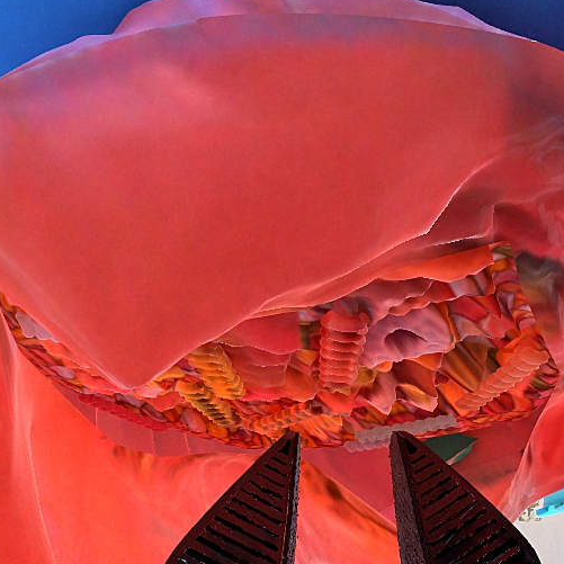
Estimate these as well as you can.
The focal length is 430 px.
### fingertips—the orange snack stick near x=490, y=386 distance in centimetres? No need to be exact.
It's 8 cm.

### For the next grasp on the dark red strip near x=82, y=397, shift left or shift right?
Going by the photo, left.

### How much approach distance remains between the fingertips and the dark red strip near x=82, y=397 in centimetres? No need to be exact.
Roughly 5 cm.

